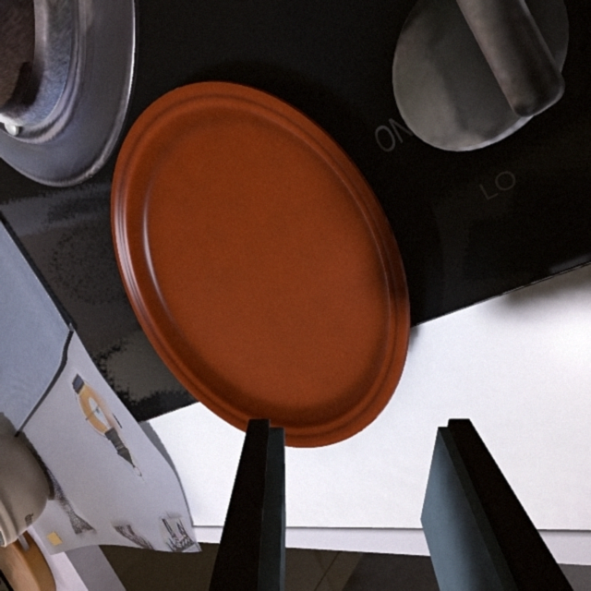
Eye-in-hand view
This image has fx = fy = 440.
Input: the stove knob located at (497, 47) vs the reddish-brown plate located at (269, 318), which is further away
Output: The reddish-brown plate.
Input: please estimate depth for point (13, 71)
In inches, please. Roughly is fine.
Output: Roughly 8 inches.
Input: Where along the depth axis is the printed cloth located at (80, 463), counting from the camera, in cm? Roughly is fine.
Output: Roughly 43 centimetres.
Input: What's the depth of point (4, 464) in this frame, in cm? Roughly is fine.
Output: Roughly 47 centimetres.
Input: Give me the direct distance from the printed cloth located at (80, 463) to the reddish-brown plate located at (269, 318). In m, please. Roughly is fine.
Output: Roughly 0.35 metres.
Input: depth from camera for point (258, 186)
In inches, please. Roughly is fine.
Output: Roughly 6 inches.
